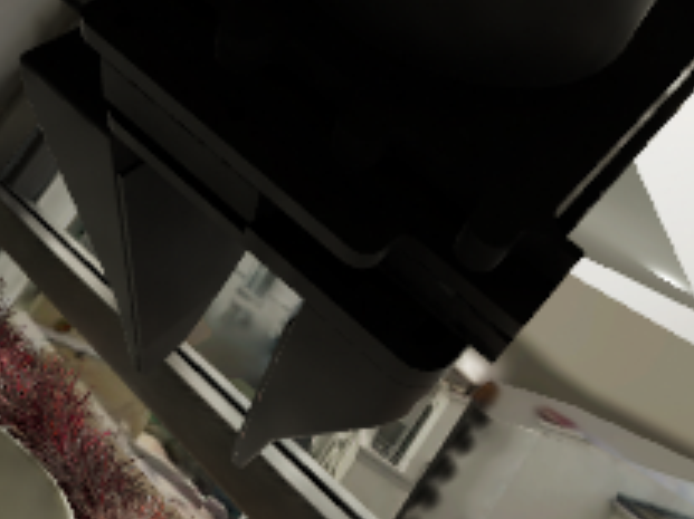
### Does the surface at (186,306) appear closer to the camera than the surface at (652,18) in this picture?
No

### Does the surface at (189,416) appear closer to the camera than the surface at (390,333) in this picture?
No

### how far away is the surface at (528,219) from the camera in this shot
Estimated at 88 millimeters.

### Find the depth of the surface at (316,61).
I'd estimate 97 millimeters.

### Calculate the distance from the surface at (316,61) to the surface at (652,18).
Roughly 56 millimeters in a straight line.

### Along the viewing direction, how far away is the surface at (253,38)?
About 95 millimeters.

